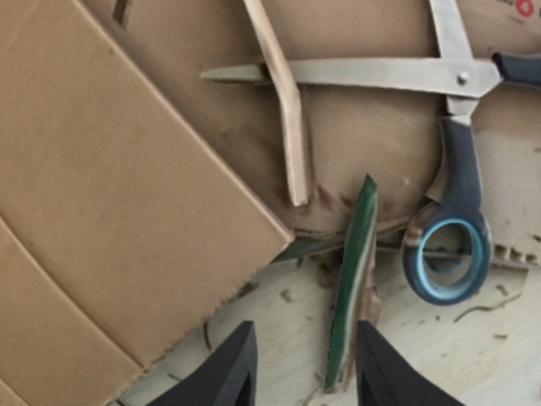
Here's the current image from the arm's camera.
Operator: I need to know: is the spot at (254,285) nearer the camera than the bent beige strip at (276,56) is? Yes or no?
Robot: no
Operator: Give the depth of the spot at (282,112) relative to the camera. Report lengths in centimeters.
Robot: 10.9 centimeters
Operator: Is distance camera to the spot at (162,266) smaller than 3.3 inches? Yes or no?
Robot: no
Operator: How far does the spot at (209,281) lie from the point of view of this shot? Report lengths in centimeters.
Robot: 13.0 centimeters
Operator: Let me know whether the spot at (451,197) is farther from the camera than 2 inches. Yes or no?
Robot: yes
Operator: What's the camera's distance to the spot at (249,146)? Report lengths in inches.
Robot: 4.9 inches
